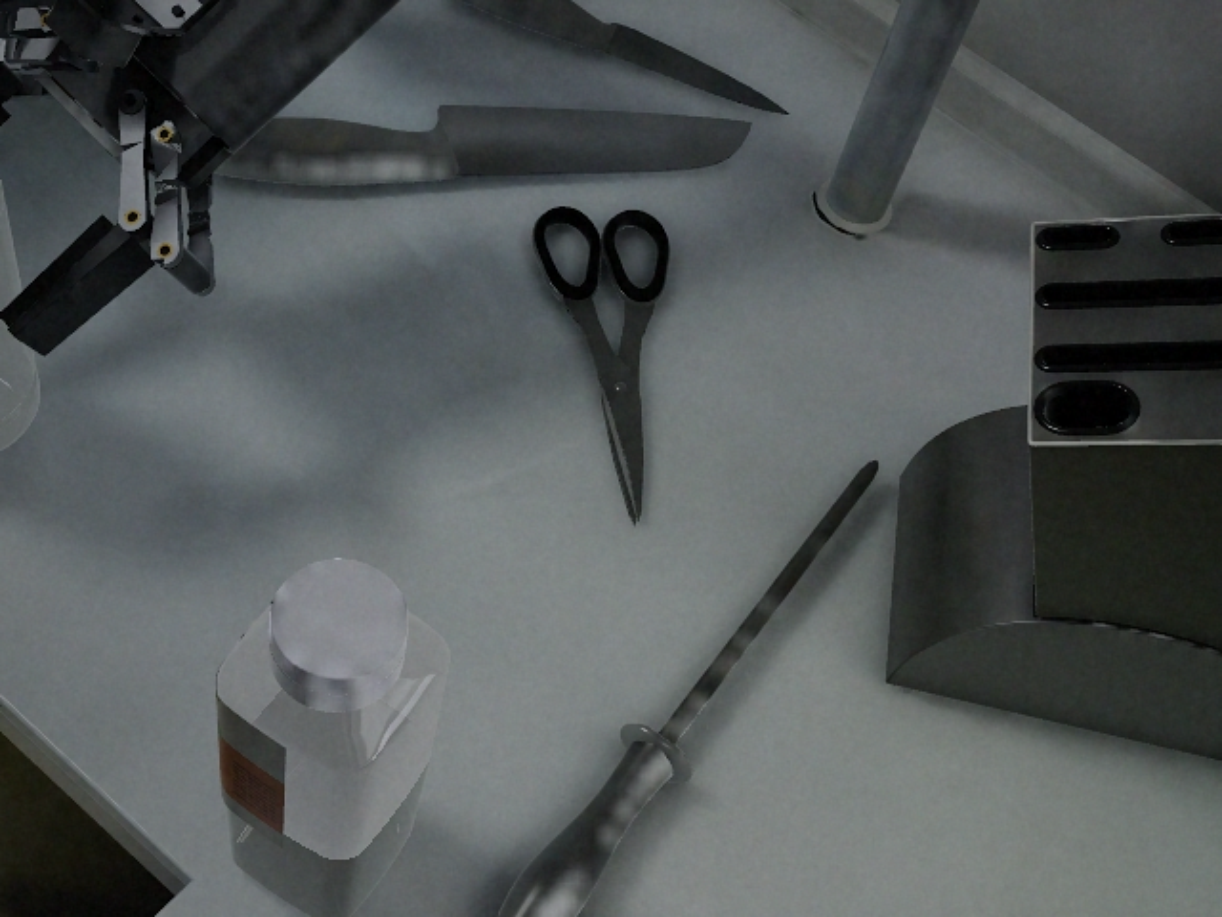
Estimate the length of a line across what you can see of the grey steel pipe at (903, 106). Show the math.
True size ≈ 3.3 cm
Endpoints: (865, 89), (927, 117)
Size in the image = √((927 − 865)² + (117 − 89)²) = 68 px
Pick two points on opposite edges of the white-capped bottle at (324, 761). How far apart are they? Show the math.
True size ≈ 7.3 cm
Endpoints: (219, 754), (427, 768)
Size in the image = √((427 − 219)² + (768 − 754)²) = 208 px
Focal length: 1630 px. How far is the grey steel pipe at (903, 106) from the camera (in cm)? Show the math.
Depth = focal length × true size ÷ size in the image = 1630 × 3.3 ÷ 68 = 79.1 cm
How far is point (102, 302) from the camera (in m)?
0.618
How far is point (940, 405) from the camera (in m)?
0.796
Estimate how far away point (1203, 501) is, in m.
0.568
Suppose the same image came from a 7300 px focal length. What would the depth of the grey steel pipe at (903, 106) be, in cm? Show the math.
Depth = focal length × true size ÷ size in the image = 7300 × 3.3 ÷ 68 = 354.3 cm
